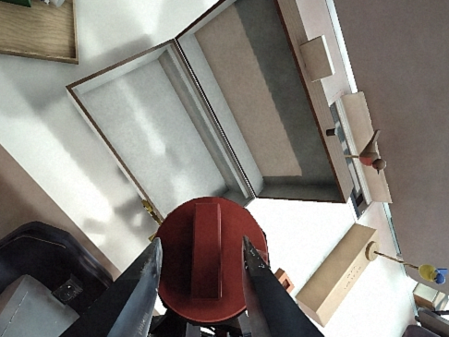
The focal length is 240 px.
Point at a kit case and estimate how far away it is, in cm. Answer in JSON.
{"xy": [274, 104], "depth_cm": 32.3}
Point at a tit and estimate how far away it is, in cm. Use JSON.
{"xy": [371, 256], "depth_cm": 64.5}
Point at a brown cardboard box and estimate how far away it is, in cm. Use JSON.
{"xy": [352, 246], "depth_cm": 65.8}
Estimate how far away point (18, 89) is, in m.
0.303
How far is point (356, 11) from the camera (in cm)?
53.0
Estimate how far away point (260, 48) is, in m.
0.289
